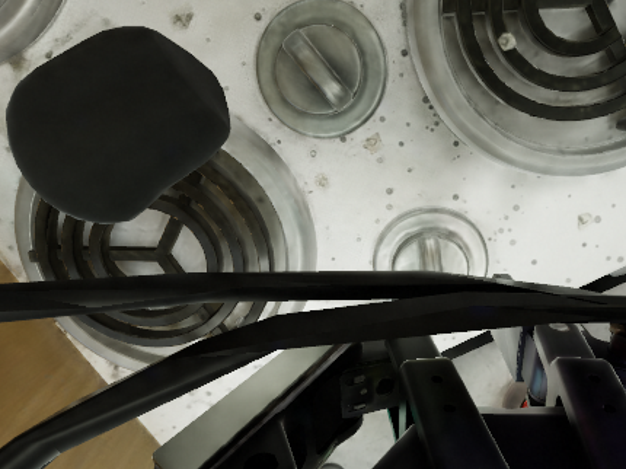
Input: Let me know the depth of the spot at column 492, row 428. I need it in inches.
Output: About 3.4 in
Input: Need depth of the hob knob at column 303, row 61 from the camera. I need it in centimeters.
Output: About 17.1 cm
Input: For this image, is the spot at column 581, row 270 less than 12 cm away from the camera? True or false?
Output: False
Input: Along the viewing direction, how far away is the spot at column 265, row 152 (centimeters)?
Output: About 19.7 cm
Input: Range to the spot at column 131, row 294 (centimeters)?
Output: About 5.3 cm
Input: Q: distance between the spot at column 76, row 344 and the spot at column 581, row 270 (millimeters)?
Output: About 252 mm
